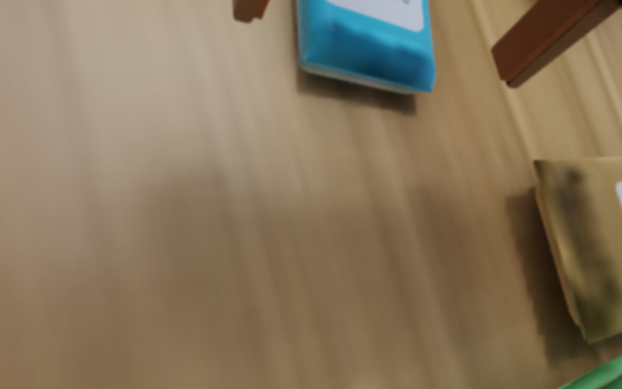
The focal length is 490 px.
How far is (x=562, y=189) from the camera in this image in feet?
0.63

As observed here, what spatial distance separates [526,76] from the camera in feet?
0.47

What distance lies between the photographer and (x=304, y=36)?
0.584 ft

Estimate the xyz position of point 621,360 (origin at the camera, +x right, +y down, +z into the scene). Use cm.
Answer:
(12.9, 6.9, 19.3)

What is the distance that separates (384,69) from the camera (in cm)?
18.2

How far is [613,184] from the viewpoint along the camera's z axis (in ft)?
0.62

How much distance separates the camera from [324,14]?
0.17 m

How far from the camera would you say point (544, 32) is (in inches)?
5.14

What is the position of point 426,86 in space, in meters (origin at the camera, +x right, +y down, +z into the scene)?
(0.046, -0.042, 0.191)

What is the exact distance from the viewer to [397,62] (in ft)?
0.59

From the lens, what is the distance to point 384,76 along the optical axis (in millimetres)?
184

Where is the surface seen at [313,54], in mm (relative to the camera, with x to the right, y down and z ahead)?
(2, -47, 172)
